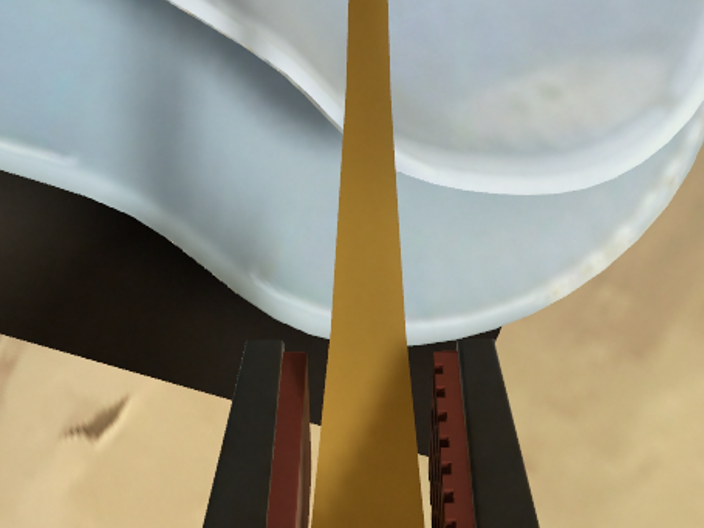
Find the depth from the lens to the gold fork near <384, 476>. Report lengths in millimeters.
Looks like 131 millimetres.

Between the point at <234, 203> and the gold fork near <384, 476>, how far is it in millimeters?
I get 108 millimetres.

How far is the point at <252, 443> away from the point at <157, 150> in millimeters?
Roughly 104 millimetres.

